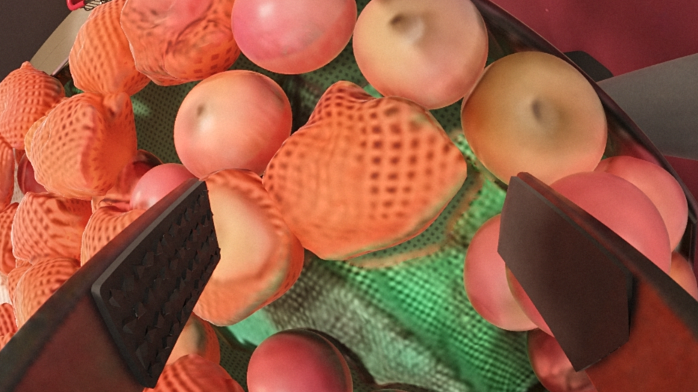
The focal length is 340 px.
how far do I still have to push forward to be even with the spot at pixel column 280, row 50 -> 112 mm.
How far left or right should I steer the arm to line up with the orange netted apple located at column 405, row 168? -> Right 27 mm.
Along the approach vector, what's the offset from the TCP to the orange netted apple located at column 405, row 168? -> 82 mm.
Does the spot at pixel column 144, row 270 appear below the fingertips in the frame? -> Yes.
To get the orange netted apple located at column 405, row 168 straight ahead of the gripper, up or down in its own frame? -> Down.
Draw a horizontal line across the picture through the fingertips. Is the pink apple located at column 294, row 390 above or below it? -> Below.
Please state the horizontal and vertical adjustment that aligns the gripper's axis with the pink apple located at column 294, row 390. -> Left 37 mm / down 141 mm.
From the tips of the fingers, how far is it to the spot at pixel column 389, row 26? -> 116 mm.
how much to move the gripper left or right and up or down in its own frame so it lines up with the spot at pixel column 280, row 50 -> Left 40 mm / up 51 mm.
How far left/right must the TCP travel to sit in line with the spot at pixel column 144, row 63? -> Left 146 mm.
